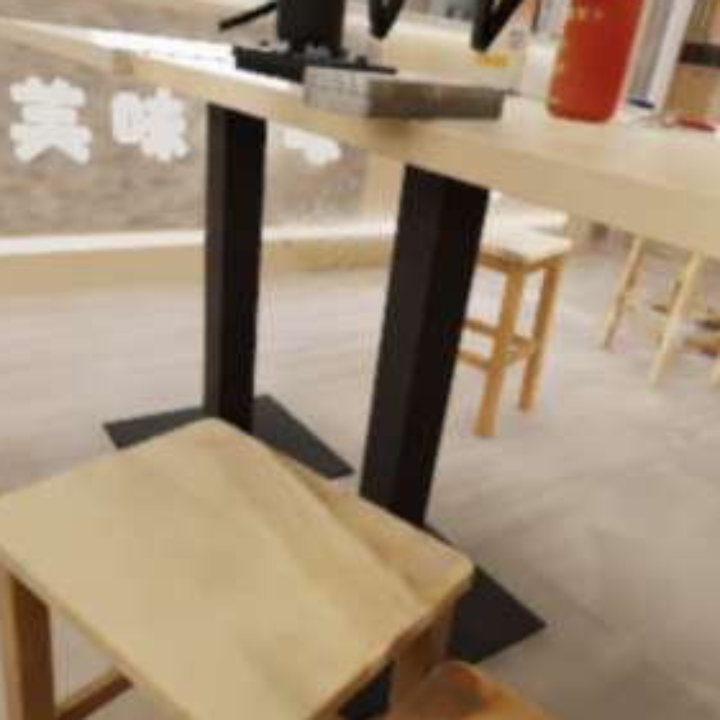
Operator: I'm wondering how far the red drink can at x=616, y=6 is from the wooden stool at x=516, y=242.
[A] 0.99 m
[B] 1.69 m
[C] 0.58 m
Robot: [A] 0.99 m
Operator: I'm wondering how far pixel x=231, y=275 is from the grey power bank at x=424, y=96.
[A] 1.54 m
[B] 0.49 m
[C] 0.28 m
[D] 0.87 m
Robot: [D] 0.87 m
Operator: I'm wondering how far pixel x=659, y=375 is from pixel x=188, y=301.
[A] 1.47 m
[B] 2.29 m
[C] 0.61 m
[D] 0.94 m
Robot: [A] 1.47 m
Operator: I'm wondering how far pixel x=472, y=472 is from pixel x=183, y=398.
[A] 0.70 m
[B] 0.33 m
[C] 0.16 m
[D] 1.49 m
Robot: [A] 0.70 m
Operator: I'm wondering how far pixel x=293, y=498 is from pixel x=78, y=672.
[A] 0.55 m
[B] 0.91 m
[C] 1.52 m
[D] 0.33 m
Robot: [A] 0.55 m
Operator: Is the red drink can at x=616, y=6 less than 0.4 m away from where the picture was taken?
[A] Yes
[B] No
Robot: [B] No
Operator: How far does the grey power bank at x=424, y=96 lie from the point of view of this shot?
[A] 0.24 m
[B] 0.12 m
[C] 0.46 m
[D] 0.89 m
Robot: [C] 0.46 m
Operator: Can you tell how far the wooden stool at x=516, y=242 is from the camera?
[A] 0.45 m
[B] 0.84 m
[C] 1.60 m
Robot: [C] 1.60 m
